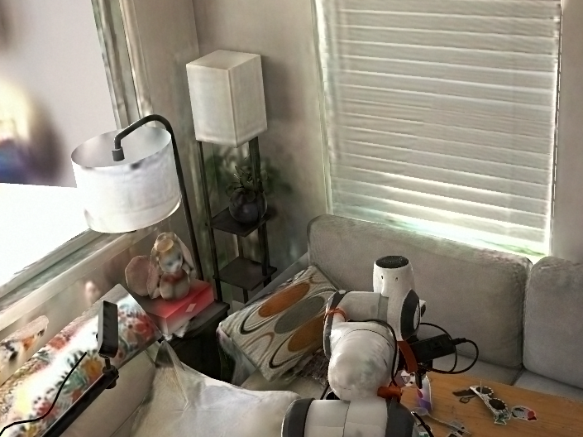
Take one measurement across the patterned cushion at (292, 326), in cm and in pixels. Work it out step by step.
Physical span ≈ 28.0 cm
Opposite edges: (269, 291), (312, 354)
Span in the image = √((312 − 269)² + (354 − 291)²) = 76 px
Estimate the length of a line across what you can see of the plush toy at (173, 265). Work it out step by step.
Physical span ≈ 24.5 cm
Opposite edges: (171, 240), (176, 301)
Span in the image = √((176 − 171)² + (301 − 240)²) = 61 px
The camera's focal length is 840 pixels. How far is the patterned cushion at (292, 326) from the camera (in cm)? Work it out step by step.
Depth = focal length × physical span ÷ span in the image = 840 × 28.0 ÷ 76 = 309.5 cm
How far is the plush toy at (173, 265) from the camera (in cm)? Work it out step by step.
Depth = focal length × physical span ÷ span in the image = 840 × 24.5 ÷ 61 = 337.4 cm
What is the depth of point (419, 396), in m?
2.004
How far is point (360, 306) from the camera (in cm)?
165.5
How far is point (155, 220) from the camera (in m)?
2.896
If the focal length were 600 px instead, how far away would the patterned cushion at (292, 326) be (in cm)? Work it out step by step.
Depth = focal length × physical span ÷ span in the image = 600 × 28.0 ÷ 76 = 221.1 cm
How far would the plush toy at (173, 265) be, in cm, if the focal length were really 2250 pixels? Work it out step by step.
Depth = focal length × physical span ÷ span in the image = 2250 × 24.5 ÷ 61 = 903.7 cm
